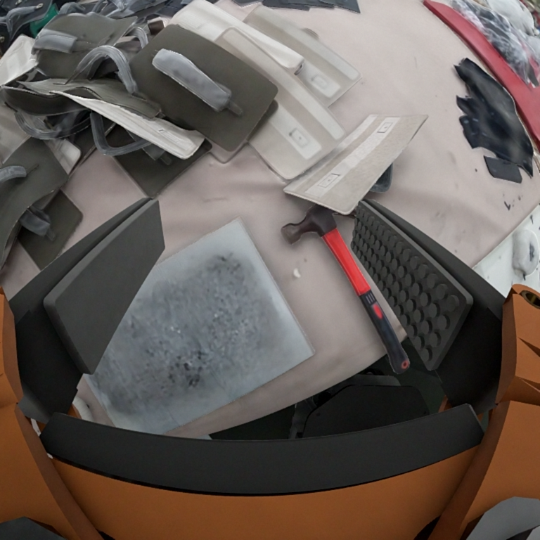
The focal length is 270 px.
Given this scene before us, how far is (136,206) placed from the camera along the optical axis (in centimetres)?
7.8

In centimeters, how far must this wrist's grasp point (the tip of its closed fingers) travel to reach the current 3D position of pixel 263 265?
22.4

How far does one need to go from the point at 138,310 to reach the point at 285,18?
517 millimetres

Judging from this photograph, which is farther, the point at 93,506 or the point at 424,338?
the point at 424,338

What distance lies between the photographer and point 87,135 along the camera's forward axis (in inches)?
12.55

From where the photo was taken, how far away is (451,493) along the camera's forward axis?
0.042 feet

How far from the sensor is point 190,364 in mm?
308

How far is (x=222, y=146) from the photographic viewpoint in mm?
335

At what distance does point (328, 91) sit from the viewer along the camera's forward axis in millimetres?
358

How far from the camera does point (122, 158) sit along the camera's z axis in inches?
13.35

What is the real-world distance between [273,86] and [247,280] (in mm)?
253

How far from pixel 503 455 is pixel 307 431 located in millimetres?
806

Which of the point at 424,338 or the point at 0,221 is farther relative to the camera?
the point at 0,221

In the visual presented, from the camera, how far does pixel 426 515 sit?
0.012 metres

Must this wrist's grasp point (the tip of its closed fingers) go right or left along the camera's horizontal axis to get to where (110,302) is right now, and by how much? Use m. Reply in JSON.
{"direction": "left", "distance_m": 0.034}

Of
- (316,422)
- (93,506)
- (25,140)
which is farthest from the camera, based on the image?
(316,422)

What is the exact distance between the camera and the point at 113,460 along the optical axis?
0.64 inches

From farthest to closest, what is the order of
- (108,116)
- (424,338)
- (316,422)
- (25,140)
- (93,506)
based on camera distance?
(316,422), (25,140), (108,116), (424,338), (93,506)

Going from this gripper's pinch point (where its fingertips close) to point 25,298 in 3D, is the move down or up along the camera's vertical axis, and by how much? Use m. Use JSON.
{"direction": "down", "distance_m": 0.028}

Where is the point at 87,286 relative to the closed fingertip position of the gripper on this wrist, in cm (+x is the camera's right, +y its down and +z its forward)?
(-3.3, 2.7, -6.0)

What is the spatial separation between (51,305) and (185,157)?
293 mm

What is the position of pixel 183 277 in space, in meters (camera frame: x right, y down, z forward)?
(-0.107, 0.009, 0.317)

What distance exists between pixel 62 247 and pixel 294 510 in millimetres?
441

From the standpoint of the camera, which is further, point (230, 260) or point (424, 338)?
point (230, 260)

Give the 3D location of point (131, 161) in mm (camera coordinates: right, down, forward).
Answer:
(-209, -164, 340)

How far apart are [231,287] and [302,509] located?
313 millimetres

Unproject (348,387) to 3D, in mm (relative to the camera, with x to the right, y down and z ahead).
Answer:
(228, 340, 695)
